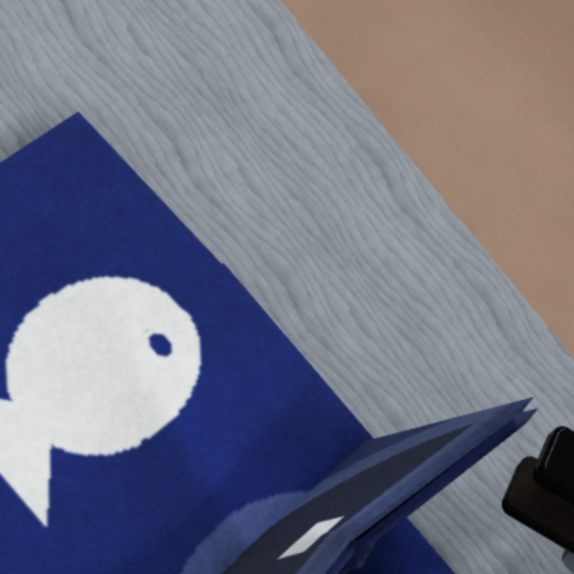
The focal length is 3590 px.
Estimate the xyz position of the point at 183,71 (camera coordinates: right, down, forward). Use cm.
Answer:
(-3.7, -7.7, 128.6)

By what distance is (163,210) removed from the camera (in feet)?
3.990

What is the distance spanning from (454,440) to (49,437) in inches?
5.19

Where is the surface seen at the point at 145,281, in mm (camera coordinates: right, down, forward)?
(-47, -2, 1192)

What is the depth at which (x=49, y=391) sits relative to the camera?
3.746ft

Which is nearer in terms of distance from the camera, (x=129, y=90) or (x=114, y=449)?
(x=114, y=449)

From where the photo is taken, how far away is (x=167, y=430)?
1.160 m

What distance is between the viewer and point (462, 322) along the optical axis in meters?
1.300

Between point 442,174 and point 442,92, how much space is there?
0.144 feet

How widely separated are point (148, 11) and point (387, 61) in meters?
0.204

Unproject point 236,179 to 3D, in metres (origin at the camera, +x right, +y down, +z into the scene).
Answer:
(-0.018, -0.038, 1.273)

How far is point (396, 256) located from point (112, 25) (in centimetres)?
13.3

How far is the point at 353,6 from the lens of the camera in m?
1.481

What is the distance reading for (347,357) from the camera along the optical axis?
1.257m

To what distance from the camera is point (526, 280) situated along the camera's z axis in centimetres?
145.2

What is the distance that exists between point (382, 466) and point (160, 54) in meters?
0.198

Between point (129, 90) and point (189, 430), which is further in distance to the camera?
point (129, 90)

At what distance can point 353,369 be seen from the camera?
4.120ft

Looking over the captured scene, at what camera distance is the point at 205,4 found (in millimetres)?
1312

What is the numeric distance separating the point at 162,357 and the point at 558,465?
0.443 ft
